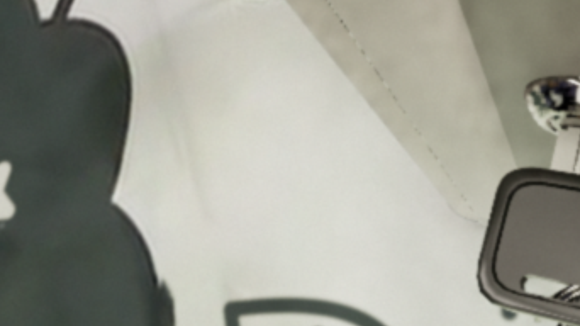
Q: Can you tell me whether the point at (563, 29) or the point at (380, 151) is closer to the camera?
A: The point at (563, 29).
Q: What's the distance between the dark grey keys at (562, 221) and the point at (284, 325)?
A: 175 mm.
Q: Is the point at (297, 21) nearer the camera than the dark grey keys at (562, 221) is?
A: No.
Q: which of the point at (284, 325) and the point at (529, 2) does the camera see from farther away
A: The point at (284, 325).
